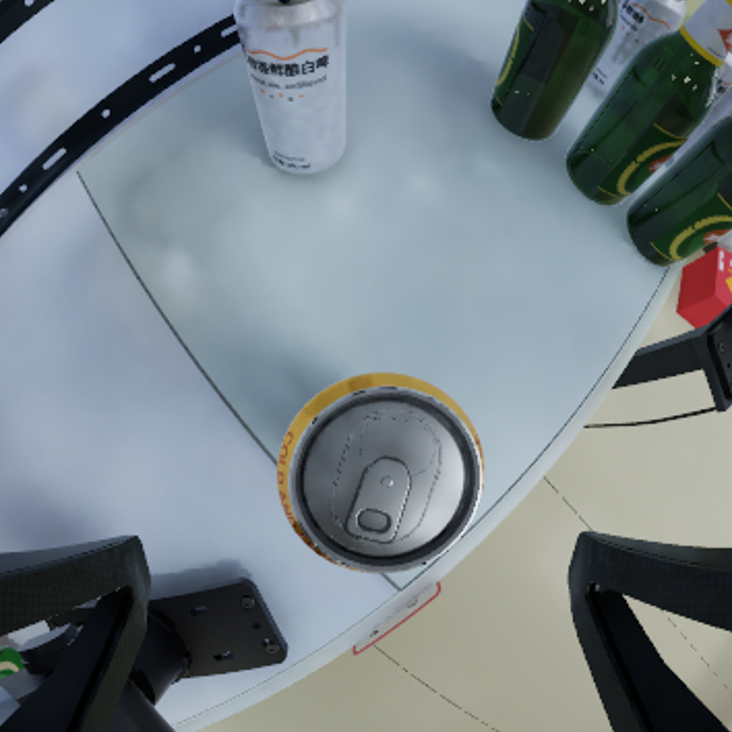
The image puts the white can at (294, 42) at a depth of 0.160 metres.
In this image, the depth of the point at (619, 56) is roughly 0.273 metres.
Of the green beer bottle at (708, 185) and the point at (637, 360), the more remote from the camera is the point at (637, 360).
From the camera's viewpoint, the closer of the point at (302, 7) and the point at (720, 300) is the point at (302, 7).
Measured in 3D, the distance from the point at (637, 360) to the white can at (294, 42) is 0.560 metres.
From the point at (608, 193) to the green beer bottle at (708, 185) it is 0.100 metres.
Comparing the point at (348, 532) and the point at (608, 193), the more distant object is the point at (608, 193).
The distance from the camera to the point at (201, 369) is 0.272 metres.
